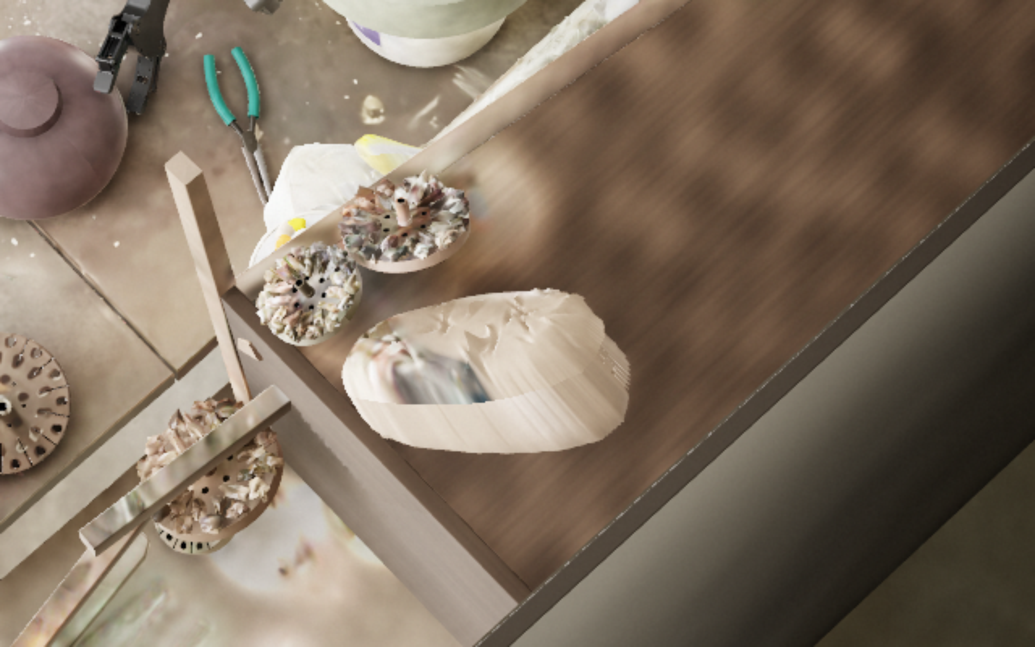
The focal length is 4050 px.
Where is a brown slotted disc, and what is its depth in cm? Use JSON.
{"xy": [8, 359], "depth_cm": 390.2}
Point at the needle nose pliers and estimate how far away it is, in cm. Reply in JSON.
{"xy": [249, 138], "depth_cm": 403.0}
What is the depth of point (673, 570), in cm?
349.4
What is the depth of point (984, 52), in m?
3.94
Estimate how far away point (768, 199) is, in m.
3.86
